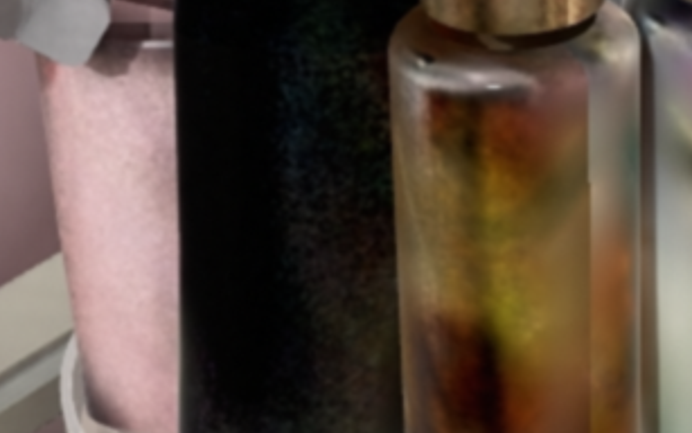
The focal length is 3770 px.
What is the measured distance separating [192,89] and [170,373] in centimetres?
9.5

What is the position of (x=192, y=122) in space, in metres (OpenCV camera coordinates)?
(-0.035, -0.021, 0.865)

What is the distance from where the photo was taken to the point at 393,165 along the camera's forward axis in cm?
82.5

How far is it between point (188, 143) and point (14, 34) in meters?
0.047

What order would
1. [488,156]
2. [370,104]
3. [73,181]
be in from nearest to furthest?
1. [488,156]
2. [370,104]
3. [73,181]

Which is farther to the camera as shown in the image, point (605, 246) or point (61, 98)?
point (61, 98)

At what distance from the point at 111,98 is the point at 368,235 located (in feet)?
0.245

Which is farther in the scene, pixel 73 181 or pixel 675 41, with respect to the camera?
pixel 73 181

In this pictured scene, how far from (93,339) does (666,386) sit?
153 millimetres

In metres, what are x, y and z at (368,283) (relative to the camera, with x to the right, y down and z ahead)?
(0.005, 0.015, 0.869)

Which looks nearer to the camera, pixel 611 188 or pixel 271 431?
pixel 611 188

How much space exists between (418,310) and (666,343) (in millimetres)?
62

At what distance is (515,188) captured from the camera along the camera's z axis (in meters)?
0.799

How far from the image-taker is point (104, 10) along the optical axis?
859 millimetres

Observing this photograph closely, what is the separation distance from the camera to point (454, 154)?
31.49 inches

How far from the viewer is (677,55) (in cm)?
81.2

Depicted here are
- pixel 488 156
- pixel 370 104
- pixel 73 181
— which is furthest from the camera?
pixel 73 181

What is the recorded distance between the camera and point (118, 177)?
0.903 metres

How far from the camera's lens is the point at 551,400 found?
0.823 metres

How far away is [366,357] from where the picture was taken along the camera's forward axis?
877 millimetres

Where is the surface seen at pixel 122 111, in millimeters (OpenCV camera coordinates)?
(-53, -25, 894)

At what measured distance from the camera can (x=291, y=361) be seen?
878 mm
